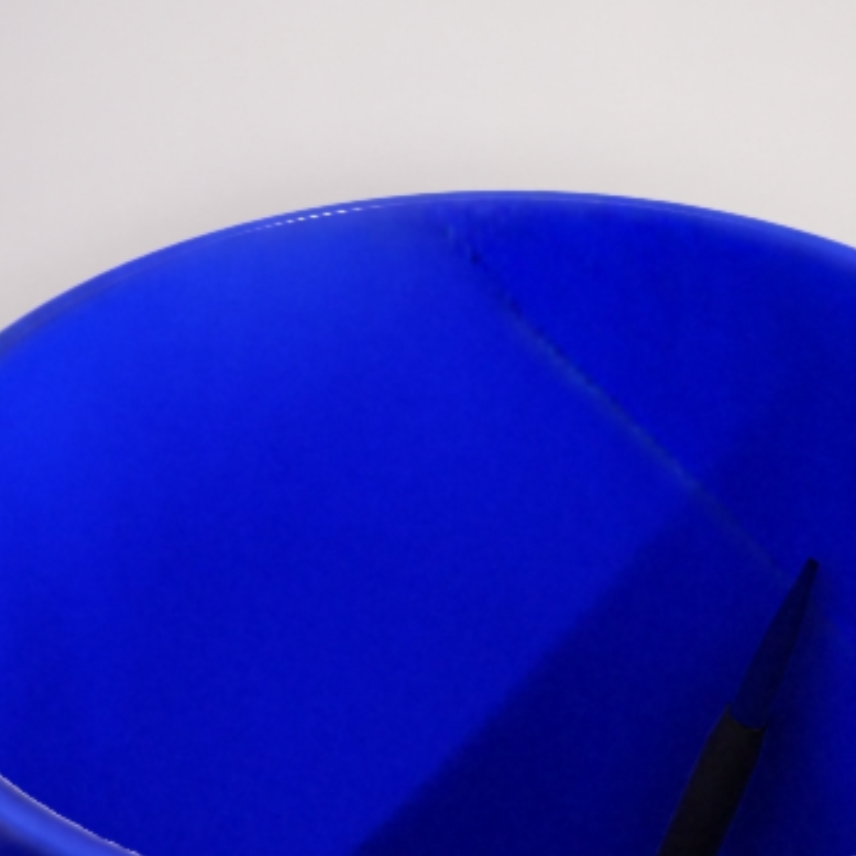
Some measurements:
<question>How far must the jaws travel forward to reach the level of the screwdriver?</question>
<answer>0.8 cm.</answer>
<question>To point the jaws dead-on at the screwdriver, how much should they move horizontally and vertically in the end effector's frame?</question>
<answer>Right: 1.8 cm, up: 1.0 cm.</answer>
